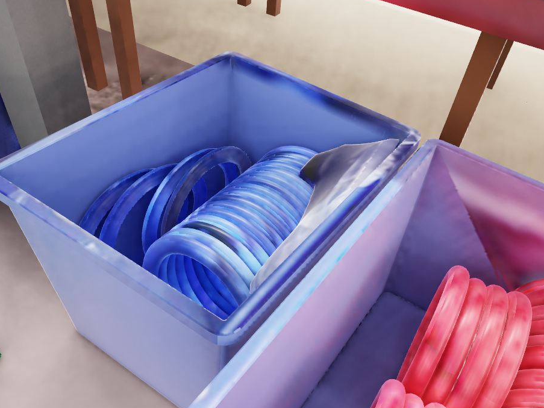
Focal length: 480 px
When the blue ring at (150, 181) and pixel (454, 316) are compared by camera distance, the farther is the blue ring at (150, 181).
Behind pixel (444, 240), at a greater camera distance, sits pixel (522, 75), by 103.7 centimeters.
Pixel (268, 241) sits 86.6 centimeters from the camera.
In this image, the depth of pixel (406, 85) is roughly 187.9 centimeters.
